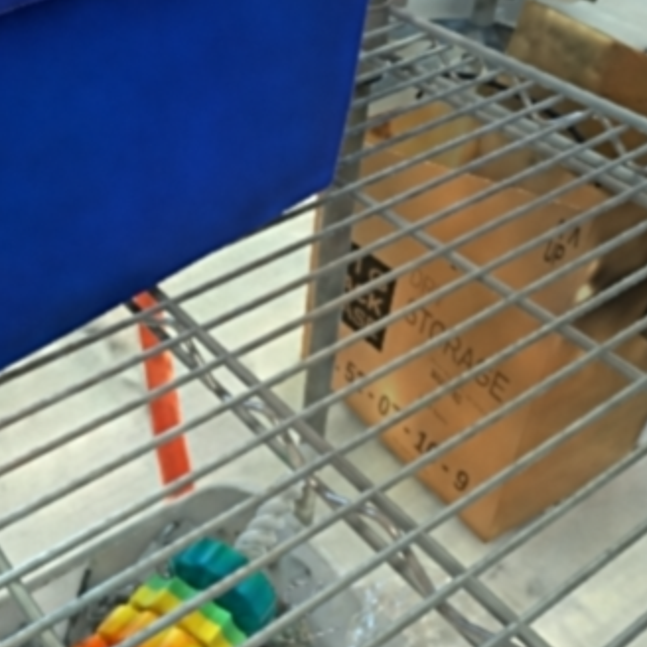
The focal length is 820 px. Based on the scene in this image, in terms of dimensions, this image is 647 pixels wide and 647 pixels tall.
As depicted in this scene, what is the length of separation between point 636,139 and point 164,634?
86.7cm

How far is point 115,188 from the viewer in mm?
283

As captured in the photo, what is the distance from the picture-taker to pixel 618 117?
462 millimetres

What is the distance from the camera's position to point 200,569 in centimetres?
64.1

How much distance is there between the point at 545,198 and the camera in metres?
0.403

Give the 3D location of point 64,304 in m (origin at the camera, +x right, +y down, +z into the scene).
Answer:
(-0.094, -0.006, 0.292)

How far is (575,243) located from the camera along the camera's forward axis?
0.856m

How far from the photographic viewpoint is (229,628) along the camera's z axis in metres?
0.616

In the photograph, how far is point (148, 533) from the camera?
31.28 inches

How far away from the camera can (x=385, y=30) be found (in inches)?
21.27

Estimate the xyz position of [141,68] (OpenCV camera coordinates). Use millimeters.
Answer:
(-58, -78, 266)

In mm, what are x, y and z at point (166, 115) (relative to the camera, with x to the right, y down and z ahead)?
(-54, -68, 285)

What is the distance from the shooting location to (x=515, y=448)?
1005 millimetres
